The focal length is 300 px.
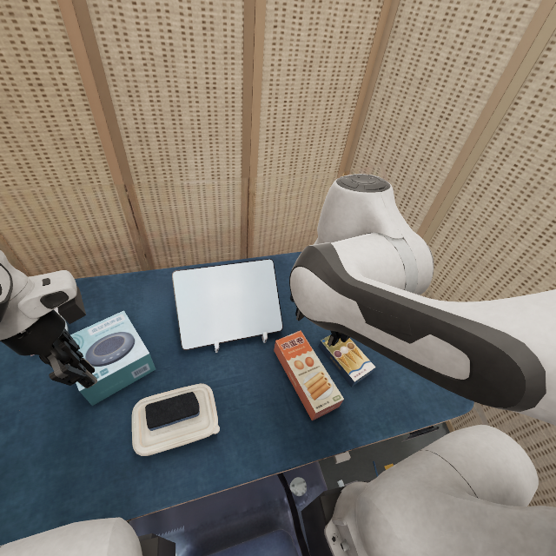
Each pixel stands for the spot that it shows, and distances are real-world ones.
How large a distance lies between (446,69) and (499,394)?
1.19 meters

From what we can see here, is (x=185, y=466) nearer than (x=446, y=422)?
Yes

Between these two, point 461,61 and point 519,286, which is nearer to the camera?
point 461,61

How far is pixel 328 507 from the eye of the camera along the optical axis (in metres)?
0.64

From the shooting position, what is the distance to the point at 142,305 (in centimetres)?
96.5

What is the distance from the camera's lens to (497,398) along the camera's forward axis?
0.20 m

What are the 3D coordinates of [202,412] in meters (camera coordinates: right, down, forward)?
(-0.178, 0.317, 0.716)

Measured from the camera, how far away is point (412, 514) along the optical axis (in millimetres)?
331

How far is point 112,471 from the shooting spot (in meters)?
0.66

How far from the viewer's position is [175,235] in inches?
56.12

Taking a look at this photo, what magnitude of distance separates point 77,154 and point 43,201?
23.7cm

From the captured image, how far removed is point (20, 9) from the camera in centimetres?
78.1

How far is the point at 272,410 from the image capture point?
30.73 inches

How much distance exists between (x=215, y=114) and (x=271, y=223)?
0.59 m

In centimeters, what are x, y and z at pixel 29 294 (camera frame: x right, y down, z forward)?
(-34.8, 2.4, 42.5)

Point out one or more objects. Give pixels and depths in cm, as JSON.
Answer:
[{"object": "whiteboard", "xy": [232, 304], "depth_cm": 88.5}, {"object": "dark eraser", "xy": [188, 410], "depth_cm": 69.2}]

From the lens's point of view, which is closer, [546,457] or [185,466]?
[185,466]

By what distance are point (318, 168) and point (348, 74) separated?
0.39 metres
